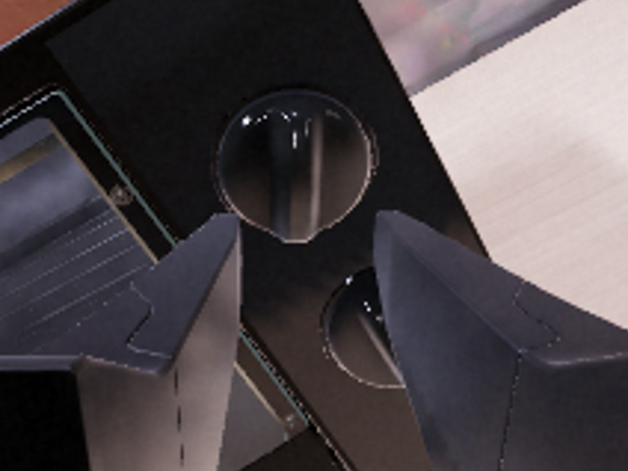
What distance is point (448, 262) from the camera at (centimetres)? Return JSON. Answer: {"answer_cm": 8.7}
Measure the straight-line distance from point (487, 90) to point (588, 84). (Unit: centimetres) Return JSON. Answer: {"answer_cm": 7.1}
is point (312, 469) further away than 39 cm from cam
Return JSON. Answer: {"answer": false}
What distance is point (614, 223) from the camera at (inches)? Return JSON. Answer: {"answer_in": 10.8}
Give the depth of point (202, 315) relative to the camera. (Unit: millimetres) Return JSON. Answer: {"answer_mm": 74}
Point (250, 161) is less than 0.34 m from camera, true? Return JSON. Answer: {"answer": true}
